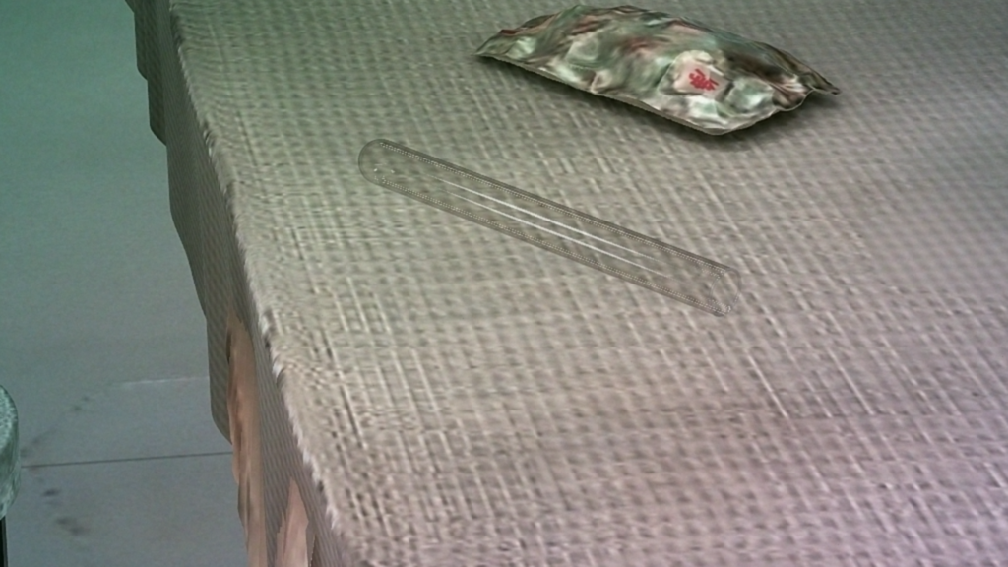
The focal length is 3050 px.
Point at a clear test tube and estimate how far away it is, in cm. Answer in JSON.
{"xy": [549, 223], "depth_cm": 124.4}
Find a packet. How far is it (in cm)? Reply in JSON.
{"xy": [660, 80], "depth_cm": 139.5}
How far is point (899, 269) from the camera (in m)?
1.249
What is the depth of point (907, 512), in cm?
106.1
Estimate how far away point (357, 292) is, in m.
1.218
